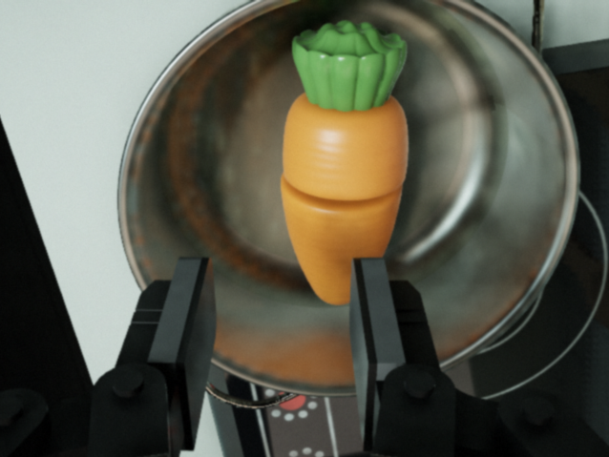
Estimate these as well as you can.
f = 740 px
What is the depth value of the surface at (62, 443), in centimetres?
about 11.9 centimetres
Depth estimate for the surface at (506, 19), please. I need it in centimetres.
about 22.9 centimetres
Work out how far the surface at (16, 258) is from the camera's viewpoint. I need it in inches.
about 34.2 inches
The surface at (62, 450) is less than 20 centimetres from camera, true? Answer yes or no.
yes
